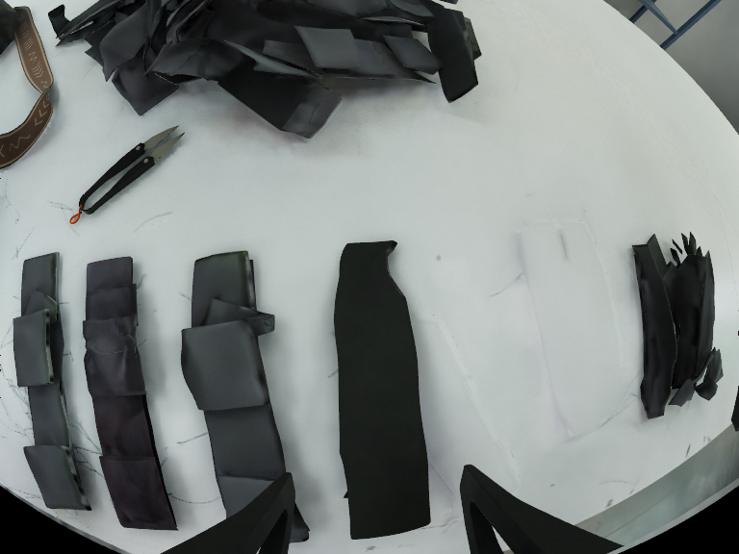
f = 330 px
[request] What's the range from the camera to the black bag at pixel (20, 139)? (Unit: cm) Leave out the unit.
[reply] 17.2
[request] is the spot at (186, 389) more distant from the lens than the spot at (588, 281)
[reply] No.
[request] Checking: how far is the black bag at pixel (20, 139) from the spot at (445, 94)? (Unit: cm) Leave out the unit.
[reply] 42.6
[request] Between the spot at (186, 389) and the spot at (588, 281), how far is it? (Unit: cm) Leave out the unit.
[reply] 36.3
[request] Is the distance from the camera to the spot at (270, 95) smaller than the distance from the camera to the spot at (478, 12)?
[reply] Yes.
